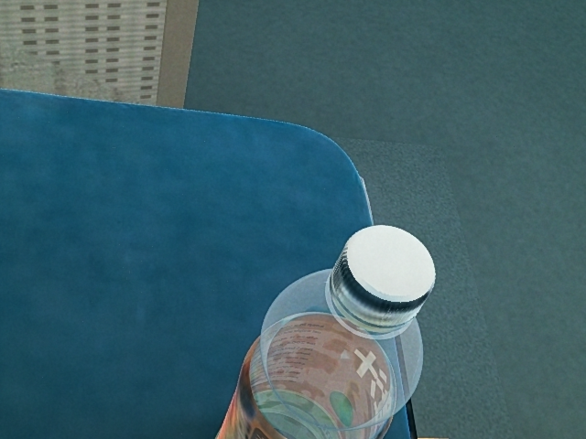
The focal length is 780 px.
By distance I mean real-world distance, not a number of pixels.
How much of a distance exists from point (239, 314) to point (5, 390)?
0.135m

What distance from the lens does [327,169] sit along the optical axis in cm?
54.7

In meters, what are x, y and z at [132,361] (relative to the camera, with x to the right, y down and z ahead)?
(-0.089, 0.079, 0.431)

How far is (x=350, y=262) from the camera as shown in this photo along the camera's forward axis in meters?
0.236

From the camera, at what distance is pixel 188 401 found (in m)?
0.425

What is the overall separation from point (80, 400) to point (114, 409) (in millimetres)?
19

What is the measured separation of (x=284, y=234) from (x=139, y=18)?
1.339ft

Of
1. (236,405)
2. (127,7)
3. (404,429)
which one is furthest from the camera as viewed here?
(127,7)

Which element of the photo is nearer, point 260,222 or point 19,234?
point 19,234

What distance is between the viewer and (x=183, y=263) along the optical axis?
47.6 cm

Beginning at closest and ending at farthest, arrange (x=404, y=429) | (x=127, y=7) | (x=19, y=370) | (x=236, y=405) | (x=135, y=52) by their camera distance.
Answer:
1. (x=236, y=405)
2. (x=19, y=370)
3. (x=404, y=429)
4. (x=127, y=7)
5. (x=135, y=52)

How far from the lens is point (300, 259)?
0.497 m

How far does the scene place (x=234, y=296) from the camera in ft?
1.543

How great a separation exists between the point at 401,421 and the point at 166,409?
0.134 metres

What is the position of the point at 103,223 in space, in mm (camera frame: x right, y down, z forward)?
(-117, 3, 481)

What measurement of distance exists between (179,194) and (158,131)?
0.056m

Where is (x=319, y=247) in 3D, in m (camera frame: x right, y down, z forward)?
(0.017, 0.018, 0.506)

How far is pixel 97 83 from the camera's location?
34.24 inches

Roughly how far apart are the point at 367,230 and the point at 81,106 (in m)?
0.343

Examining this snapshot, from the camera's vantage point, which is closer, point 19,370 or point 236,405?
point 236,405

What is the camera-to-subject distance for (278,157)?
54.4 cm

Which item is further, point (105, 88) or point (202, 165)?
point (105, 88)

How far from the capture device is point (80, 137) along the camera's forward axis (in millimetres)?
517
